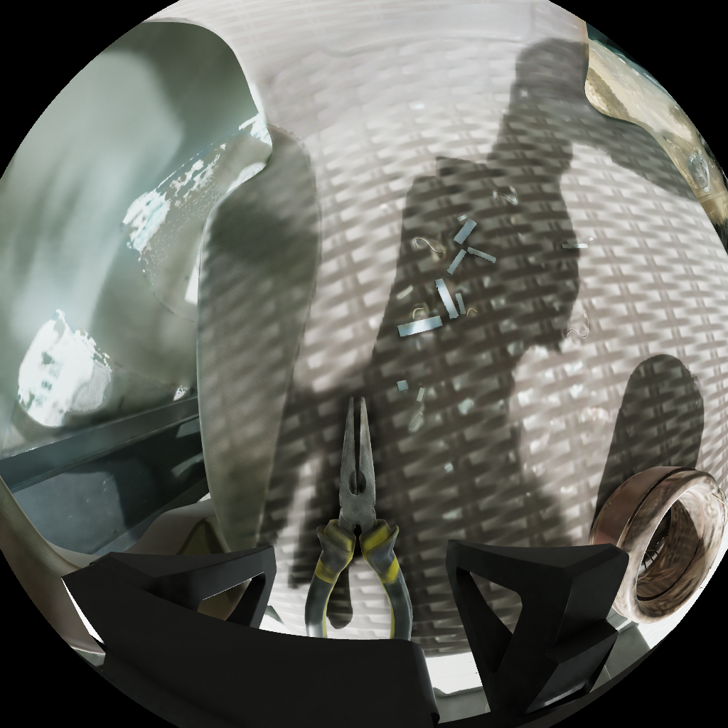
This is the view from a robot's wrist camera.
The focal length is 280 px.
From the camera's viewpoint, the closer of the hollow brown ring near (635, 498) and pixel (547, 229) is the hollow brown ring near (635, 498).
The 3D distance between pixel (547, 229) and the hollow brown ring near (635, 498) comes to 19.5 cm.
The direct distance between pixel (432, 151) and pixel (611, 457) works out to 26.7 cm.
